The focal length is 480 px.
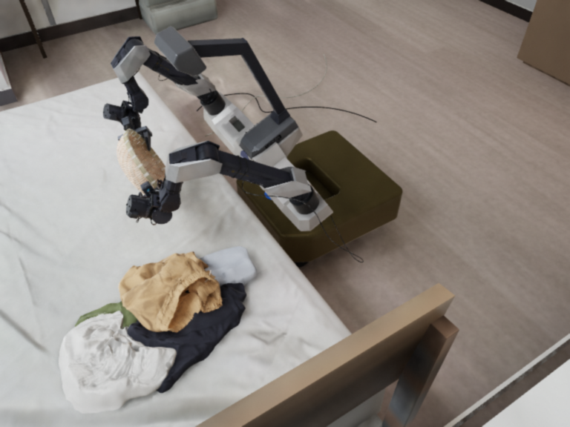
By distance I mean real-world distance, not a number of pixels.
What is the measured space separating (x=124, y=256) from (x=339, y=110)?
171.7 cm

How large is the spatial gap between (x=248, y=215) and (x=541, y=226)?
1398 mm

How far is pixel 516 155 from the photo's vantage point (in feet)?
8.457

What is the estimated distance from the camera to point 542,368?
5.720ft

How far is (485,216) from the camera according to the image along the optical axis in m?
2.274

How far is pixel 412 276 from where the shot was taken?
2.038 m

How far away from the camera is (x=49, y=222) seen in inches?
68.65

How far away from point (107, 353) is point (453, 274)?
1403 millimetres

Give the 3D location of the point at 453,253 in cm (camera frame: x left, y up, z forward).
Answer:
(-74.1, -17.5, 212.3)

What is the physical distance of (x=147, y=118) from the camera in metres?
2.182

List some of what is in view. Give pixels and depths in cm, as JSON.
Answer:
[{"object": "white crumpled garment", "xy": [93, 367], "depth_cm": 131.4}, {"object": "light blue grey garment", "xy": [238, 265], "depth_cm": 153.2}, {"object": "black garment", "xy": [192, 335], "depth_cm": 137.0}]

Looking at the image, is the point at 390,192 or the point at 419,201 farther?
the point at 419,201

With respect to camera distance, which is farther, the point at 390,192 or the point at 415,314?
the point at 390,192

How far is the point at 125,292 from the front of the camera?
4.739ft

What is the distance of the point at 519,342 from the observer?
1819 mm

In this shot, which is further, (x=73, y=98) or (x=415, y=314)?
(x=73, y=98)

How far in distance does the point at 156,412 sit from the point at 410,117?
2.198 metres

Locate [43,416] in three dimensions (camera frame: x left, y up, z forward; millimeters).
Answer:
(625, -525, 1246)
